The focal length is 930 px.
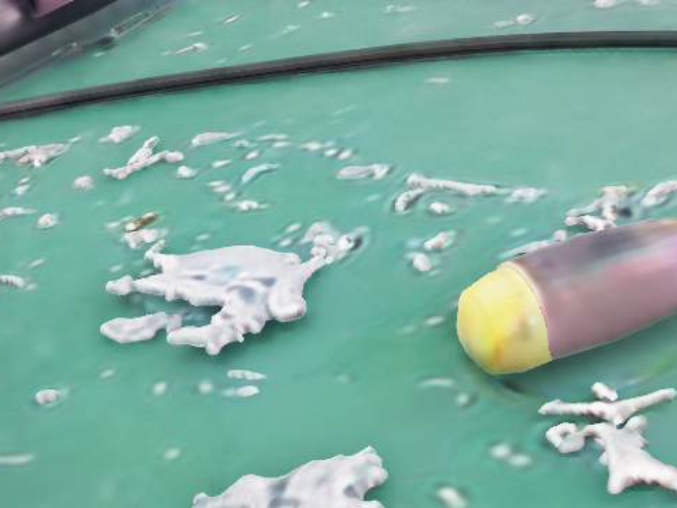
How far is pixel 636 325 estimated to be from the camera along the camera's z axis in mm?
230

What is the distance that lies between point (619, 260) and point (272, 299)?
0.309ft

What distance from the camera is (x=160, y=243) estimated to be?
298 millimetres

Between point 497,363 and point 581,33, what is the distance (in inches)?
7.47

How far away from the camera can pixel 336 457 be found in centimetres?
21.8

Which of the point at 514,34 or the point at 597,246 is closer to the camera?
the point at 597,246

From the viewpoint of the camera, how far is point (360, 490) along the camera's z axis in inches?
8.30

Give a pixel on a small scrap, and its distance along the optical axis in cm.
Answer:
[120, 335], 26.6 cm

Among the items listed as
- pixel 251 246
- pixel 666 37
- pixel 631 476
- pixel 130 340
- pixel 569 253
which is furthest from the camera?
pixel 666 37

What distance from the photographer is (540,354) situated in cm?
22.3

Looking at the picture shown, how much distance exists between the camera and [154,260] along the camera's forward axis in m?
0.289

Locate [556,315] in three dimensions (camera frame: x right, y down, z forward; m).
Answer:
(0.051, 0.014, 0.220)

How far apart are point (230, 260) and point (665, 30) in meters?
0.196

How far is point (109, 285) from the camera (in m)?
0.280

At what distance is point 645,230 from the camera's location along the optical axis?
0.767 ft

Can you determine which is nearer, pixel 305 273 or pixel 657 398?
pixel 657 398

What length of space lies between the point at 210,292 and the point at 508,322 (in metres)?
0.092

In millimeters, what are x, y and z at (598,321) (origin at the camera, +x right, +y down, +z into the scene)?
(62, 16, 223)

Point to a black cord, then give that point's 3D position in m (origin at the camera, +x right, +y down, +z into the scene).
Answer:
(165, 82), at (-0.071, -0.071, 0.385)
